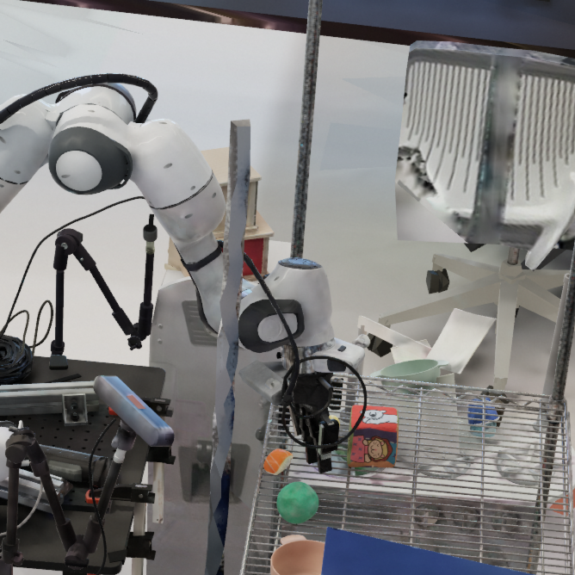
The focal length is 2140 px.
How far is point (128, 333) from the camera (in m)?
3.78
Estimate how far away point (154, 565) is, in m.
4.23
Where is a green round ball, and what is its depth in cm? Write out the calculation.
Position in the image: (295, 496)
Edge pixels: (280, 515), (314, 490)
Apparent size = √((314 − 280)² + (515 − 490)²) = 42 px
Actual size ≈ 6.8 cm
Distance = focal length × actual size / apparent size = 2140 × 6.8 / 42 = 346.5 cm
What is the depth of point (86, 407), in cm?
361.7
